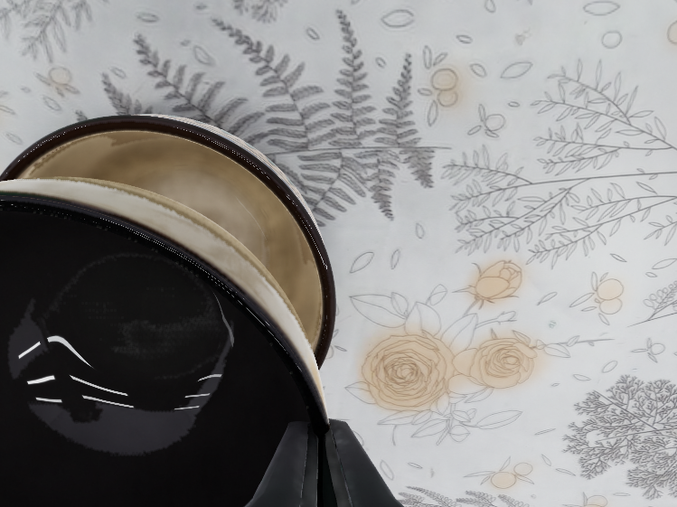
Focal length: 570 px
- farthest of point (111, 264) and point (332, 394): point (332, 394)
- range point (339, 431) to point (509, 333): 6.1 inches
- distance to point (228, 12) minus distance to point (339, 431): 3.4 inches
